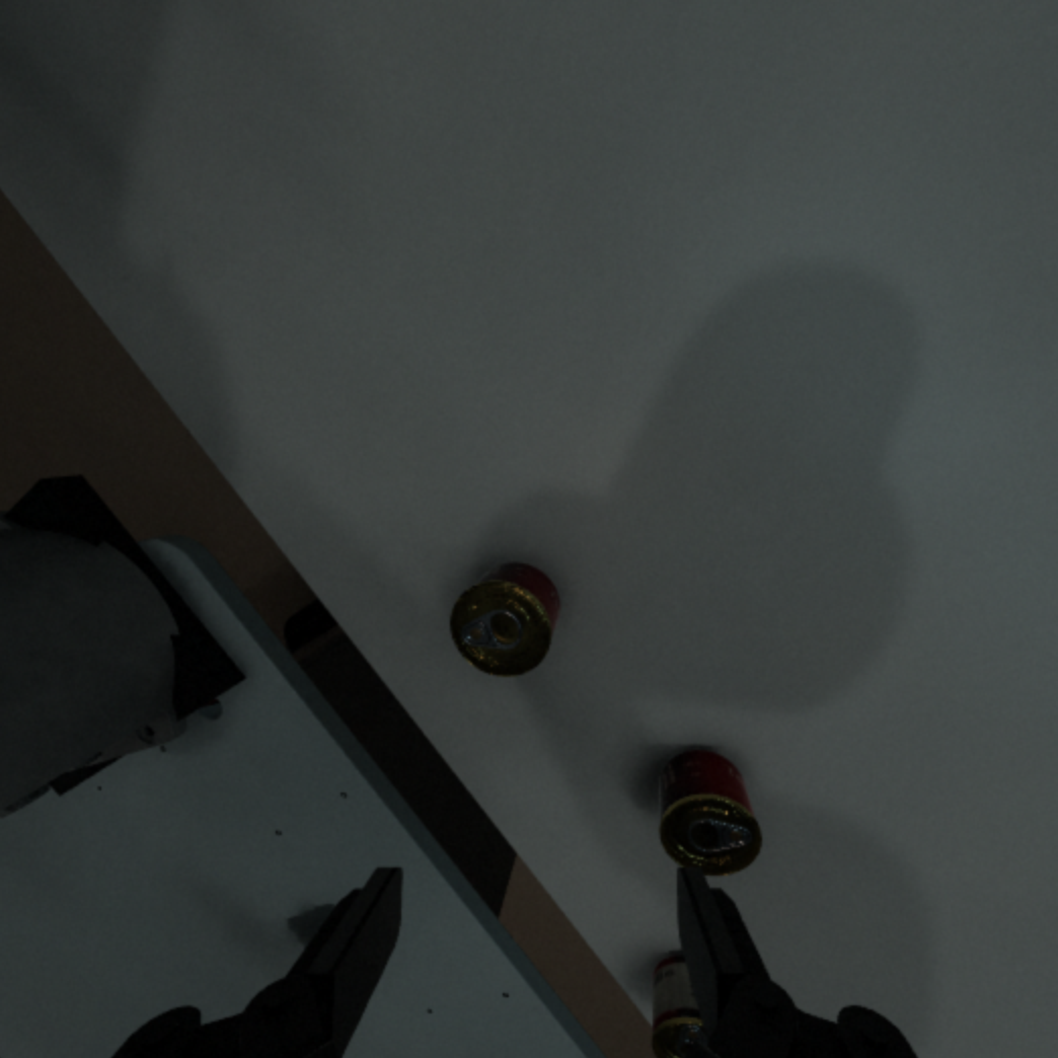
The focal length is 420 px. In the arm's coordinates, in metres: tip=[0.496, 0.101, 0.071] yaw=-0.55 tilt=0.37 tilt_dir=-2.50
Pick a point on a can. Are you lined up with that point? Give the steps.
Can: at (708, 791)
Spot straight below the gripper: (586, 668)
Gap right in the picture ≈ 0.069 m
Gap up in the picture ≈ -0.046 m
Picture right, in the arm's axes = (cos(yaw), sin(yaw)) = (cos(-0.55), sin(-0.55)) = (0.853, -0.523)
Picture up, in the arm's axes = (-sin(yaw), cos(yaw)) = (0.523, 0.853)
Move = gap right · picture right + gap up · picture up = 0.069 · (0.853, -0.523) + (-0.046) · (0.523, 0.853) = (0.035, -0.075) m
Goal = tip + move = (0.496, 0.101) + (0.035, -0.075) = (0.531, 0.026) m
Distance to move = √(0.035² + (-0.075)²) = 0.083 m
Lined up (within 0.02 m)? 0.083 ≥ 0.02, so no
